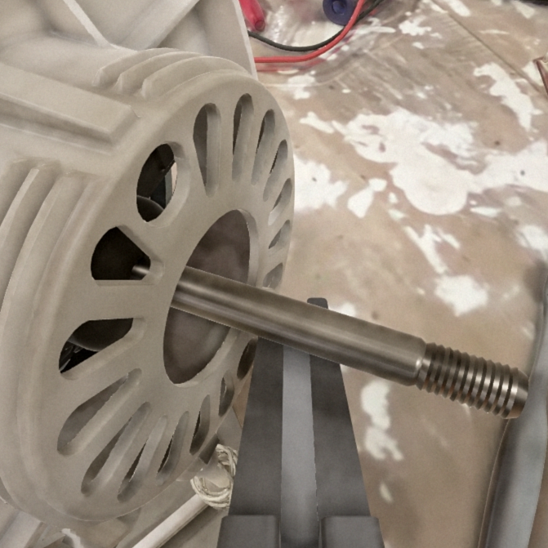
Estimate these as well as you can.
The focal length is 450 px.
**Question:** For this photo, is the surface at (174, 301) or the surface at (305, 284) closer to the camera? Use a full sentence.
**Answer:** The surface at (174, 301) and the surface at (305, 284) differ in depth, and the closer of them is the surface at (174, 301).

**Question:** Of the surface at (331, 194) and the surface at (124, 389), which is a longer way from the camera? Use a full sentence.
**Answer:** Between the surface at (331, 194) and the surface at (124, 389), the more distant from the lens is the surface at (331, 194).

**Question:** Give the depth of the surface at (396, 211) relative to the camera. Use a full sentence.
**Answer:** The camera's distance to the surface at (396, 211) comes out to 256 mm.

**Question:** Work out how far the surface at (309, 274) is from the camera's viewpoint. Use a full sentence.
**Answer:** Seen from the camera, the surface at (309, 274) lies at a depth of 238 mm.

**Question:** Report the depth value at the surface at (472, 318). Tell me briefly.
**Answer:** The surface at (472, 318) is at a depth of 223 mm.

